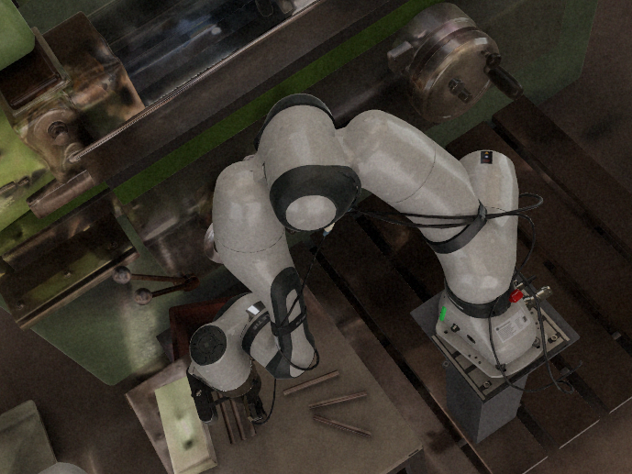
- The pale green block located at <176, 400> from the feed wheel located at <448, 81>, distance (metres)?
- 0.94 meters
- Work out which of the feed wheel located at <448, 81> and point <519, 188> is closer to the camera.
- The feed wheel located at <448, 81>
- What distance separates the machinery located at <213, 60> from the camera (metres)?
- 1.68 meters
